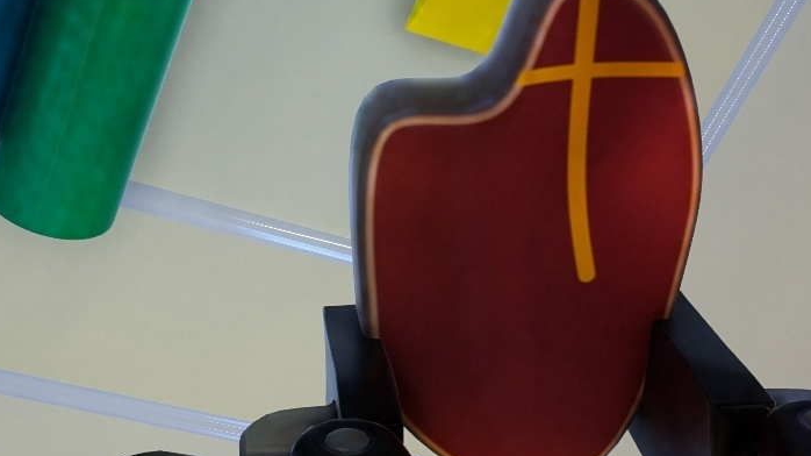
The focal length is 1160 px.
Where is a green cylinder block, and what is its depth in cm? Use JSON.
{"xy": [80, 90], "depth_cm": 22.9}
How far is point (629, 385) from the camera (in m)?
0.159
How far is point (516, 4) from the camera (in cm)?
14.3
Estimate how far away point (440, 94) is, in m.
0.144
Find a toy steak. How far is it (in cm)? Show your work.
Pixel: (572, 121)
Opposite edges: (350, 216), (696, 216)
Apparent size = 696 - 350 = 346 px
Physical size ≈ 4.4 cm
Depth = focal length · physical size / apparent size = 1160 · 4.4 / 346 = 14.8 cm
